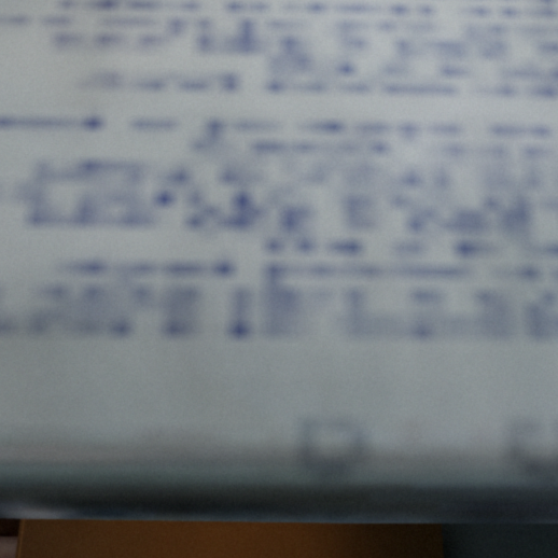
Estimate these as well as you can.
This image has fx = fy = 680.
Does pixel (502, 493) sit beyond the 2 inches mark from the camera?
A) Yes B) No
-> A
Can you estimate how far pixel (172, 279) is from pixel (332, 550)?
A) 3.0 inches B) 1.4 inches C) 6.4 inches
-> C
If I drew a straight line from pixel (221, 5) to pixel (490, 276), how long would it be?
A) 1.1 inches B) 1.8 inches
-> B
